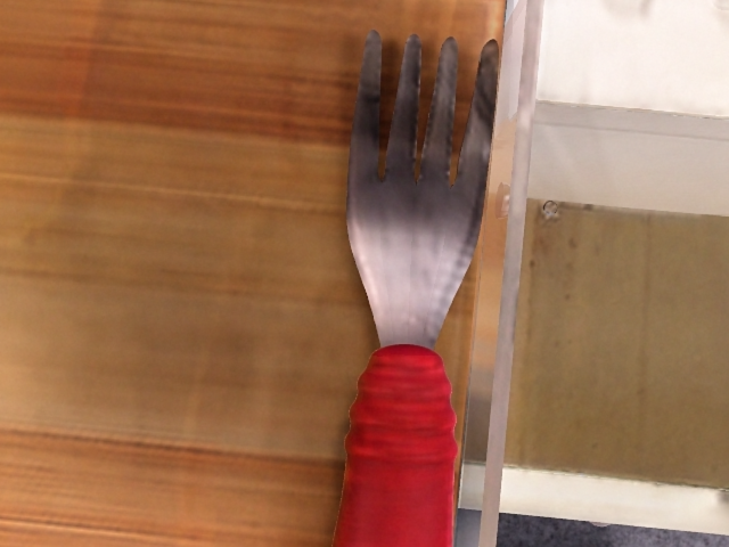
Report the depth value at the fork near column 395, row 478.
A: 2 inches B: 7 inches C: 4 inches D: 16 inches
C
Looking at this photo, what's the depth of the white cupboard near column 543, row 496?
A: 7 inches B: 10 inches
A
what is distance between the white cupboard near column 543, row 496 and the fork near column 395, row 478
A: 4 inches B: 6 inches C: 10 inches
A
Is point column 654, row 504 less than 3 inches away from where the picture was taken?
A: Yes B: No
B
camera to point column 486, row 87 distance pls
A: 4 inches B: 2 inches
A
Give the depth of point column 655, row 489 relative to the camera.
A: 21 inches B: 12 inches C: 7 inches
C
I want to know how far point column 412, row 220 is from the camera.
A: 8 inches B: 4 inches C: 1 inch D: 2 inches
B
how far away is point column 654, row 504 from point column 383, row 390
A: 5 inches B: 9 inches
A
